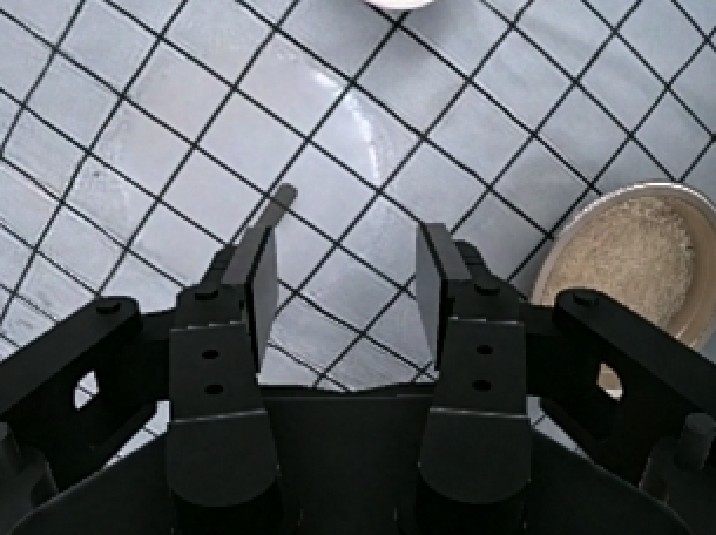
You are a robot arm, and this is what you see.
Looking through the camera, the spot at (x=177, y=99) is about 30.3 centimeters away.
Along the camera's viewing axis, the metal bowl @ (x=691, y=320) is 33.8 centimeters out.
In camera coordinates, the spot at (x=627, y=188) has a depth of 28.8 centimeters.
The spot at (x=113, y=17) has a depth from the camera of 28.3 centimeters.
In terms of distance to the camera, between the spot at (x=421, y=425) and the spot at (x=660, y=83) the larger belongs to the spot at (x=660, y=83).
